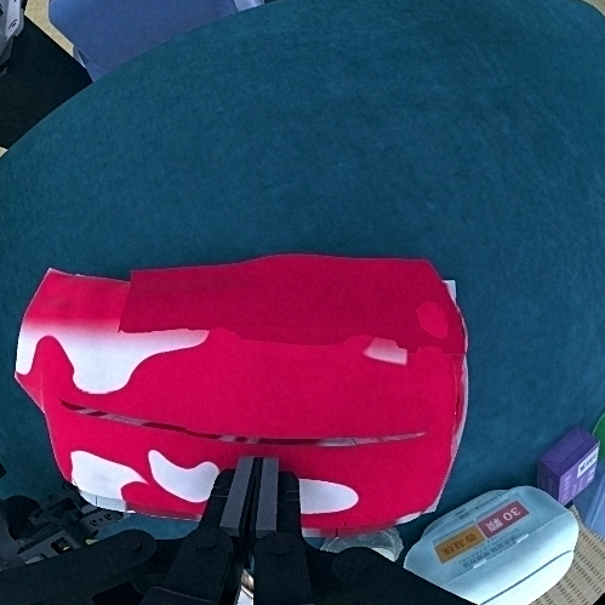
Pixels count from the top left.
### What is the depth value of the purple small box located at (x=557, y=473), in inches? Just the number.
8.2

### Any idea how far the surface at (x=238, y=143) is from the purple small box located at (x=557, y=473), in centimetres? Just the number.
42.4

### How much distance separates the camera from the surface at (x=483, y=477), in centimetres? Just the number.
24.2

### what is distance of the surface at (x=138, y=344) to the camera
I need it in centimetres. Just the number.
12.1

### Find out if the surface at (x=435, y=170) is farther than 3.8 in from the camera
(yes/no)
yes

